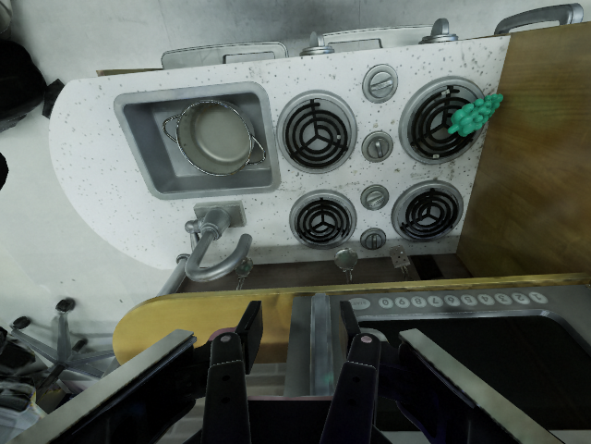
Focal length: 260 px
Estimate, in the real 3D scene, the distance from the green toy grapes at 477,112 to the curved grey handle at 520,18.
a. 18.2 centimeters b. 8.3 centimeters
a.
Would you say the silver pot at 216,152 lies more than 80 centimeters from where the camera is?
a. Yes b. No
b.
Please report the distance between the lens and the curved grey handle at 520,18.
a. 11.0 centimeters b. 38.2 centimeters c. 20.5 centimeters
b.
